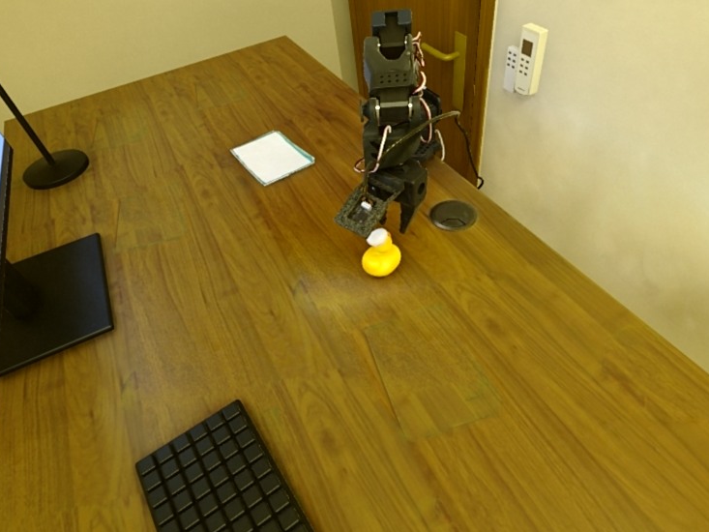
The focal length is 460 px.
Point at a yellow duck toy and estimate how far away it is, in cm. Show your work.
Pixel: (377, 255)
Edge pixels: (377, 275), (387, 231)
Apparent size = √((387 − 377)² + (275 − 231)²) = 45 px
Real size ≈ 6.2 cm
Distance from the camera = focal length × real size / apparent size = 460 × 6.2 / 45 = 63.4 cm
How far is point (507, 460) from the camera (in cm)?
44.2
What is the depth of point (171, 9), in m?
1.806
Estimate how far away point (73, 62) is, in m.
1.771
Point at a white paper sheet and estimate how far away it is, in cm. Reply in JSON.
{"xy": [265, 162], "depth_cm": 83.3}
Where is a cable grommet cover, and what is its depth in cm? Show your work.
Pixel: (462, 213)
Edge pixels: (429, 215), (476, 215)
Apparent size = 476 − 429 = 47 px
Real size ≈ 6.9 cm
Distance from the camera = focal length × real size / apparent size = 460 × 6.9 / 47 = 67.5 cm
